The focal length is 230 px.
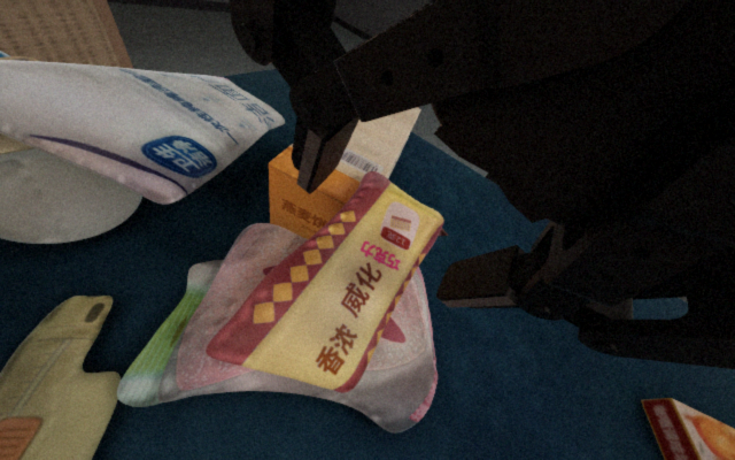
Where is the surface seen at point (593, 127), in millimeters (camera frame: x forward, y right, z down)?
(36, 35, -16)

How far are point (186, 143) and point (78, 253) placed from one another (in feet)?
0.35

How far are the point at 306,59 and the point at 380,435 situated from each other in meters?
0.18

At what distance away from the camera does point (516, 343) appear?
205 millimetres

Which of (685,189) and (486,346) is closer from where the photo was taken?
(685,189)

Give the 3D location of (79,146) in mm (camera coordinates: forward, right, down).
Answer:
(108, -133, -38)

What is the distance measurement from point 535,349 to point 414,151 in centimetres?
28.9

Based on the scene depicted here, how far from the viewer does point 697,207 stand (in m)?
0.03

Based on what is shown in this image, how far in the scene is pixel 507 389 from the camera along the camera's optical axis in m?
0.18

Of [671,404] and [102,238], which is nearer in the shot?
[102,238]

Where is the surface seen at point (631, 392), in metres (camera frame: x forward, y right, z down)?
(0.208, 0.234, 0.144)

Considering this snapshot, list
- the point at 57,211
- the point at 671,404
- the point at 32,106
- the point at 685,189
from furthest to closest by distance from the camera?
the point at 671,404
the point at 57,211
the point at 32,106
the point at 685,189

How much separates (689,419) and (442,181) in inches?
11.85

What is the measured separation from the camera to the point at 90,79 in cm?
13.0

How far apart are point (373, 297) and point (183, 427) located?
0.12m

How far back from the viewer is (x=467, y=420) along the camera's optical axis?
15.7 cm

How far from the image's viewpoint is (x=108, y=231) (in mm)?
163

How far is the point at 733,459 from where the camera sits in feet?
0.56

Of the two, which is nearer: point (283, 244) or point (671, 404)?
point (283, 244)

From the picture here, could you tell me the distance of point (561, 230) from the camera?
0.06 meters

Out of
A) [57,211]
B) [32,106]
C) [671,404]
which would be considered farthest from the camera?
[671,404]

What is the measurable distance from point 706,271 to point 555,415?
18.5cm

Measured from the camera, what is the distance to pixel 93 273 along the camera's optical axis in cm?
14.6
